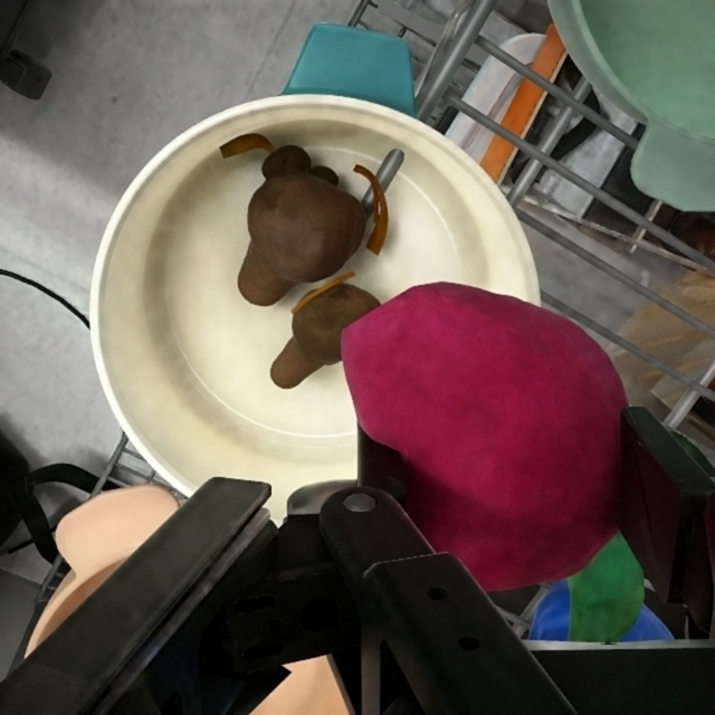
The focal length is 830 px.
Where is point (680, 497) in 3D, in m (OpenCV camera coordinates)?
(0.051, 0.022, 0.131)

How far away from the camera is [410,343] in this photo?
0.143m

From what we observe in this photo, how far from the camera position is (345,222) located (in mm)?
248

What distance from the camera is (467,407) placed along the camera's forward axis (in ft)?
0.465

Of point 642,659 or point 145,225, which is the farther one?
point 145,225

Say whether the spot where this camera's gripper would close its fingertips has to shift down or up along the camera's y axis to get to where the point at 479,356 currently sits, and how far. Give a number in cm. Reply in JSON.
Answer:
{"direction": "up", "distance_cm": 1.9}

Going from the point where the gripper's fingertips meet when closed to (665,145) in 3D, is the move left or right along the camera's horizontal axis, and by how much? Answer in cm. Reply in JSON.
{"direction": "right", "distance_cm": 5.6}

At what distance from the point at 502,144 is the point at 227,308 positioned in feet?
1.422

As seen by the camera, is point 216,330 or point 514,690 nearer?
point 514,690

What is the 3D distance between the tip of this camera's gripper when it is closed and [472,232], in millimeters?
123

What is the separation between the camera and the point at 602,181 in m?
0.650

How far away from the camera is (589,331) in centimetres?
75.2

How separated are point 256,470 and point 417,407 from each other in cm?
14.1

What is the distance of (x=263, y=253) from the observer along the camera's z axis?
249mm

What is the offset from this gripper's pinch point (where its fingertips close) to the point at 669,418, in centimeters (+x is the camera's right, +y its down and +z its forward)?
(9.3, 0.5, 15.2)

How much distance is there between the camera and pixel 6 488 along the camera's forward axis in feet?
3.181

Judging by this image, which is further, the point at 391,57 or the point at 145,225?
the point at 145,225

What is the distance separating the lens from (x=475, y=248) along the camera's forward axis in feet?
0.918

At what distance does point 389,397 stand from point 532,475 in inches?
1.13

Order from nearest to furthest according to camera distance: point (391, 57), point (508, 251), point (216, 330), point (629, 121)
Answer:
point (391, 57), point (508, 251), point (216, 330), point (629, 121)

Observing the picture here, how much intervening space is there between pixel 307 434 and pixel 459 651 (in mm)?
212

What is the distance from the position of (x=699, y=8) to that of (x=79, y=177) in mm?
831

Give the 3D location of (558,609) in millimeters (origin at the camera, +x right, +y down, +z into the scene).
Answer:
(75, 94, 311)

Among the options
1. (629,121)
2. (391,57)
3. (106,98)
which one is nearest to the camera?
(391,57)

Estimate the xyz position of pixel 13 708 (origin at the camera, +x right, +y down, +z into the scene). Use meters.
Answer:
(-0.032, 0.032, 0.077)

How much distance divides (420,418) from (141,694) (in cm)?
6.9

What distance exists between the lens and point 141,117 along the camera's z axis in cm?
95.2
